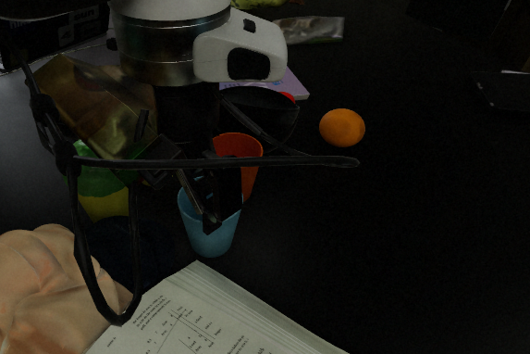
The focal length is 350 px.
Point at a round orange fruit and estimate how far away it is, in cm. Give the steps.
Position in the image: (337, 120)
Opposite edges: (319, 127), (365, 127)
Size in pixels = 365 − 319 = 46 px
Physical size ≈ 7.5 cm
Depth = focal length × physical size / size in pixels = 350 × 7.5 / 46 = 57.1 cm
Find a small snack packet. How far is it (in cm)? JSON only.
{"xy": [314, 25], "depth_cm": 98.7}
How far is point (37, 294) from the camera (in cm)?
33.4
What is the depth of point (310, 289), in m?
0.425
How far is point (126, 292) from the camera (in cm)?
37.9
